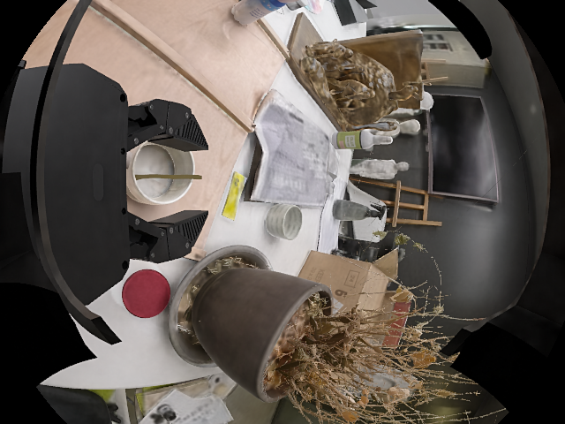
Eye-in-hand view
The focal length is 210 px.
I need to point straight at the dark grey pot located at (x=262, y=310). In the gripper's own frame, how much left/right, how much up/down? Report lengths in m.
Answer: right 0.059, down 0.165
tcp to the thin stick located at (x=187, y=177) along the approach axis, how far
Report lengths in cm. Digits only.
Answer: 3.9
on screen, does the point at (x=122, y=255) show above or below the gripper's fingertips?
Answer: below
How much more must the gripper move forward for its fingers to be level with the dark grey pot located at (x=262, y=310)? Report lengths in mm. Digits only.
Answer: 29
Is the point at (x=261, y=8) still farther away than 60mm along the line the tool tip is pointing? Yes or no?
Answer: yes
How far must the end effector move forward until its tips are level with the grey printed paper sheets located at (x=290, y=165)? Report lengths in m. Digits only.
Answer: 0.329
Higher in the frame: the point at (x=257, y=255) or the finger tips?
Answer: the finger tips
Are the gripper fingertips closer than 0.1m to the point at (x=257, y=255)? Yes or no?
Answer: no
